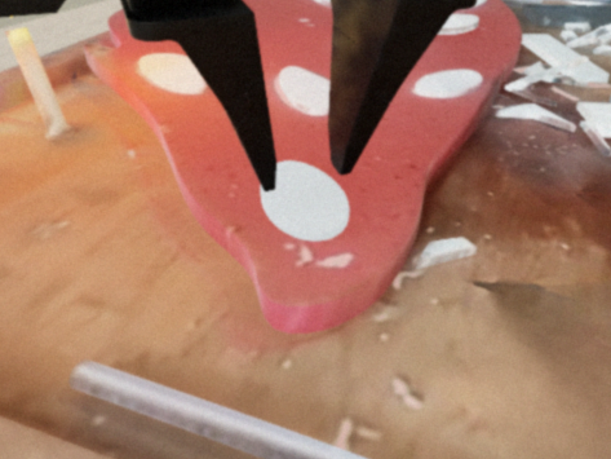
Pick the nearer of the spot at pixel (510,69) and the white scrap located at (442,255).
It looks like the white scrap located at (442,255) is nearer.
For the log: distance between the white scrap located at (442,255) and the spot at pixel (606,151) in centimeters?
It comes to 12.8 centimetres.
Between the spot at pixel (275,312) and the spot at pixel (380,157), which is nearer the lens?
It's the spot at pixel (275,312).
